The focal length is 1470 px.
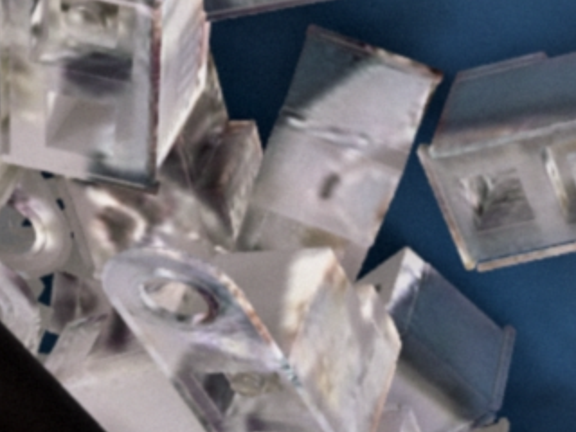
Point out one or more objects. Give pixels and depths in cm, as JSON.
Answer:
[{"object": "silver housing", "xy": [342, 90], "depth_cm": 18.1}]

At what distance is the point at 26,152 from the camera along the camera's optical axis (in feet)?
0.532

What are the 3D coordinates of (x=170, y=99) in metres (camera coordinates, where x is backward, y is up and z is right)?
(-0.161, 0.013, -0.013)

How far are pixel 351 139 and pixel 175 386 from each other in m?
0.036

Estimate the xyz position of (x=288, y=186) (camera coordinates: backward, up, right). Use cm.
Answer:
(-17.8, 0.4, 0.0)

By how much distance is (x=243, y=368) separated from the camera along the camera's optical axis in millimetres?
172

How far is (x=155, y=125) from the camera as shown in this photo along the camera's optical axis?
155mm

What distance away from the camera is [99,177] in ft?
0.531

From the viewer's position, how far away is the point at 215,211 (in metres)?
0.189

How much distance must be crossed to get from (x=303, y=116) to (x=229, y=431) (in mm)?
41

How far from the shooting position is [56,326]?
0.209 meters

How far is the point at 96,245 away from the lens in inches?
7.78

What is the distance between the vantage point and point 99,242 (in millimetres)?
197

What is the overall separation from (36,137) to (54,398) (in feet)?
0.213

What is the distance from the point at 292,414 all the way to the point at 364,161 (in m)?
0.032
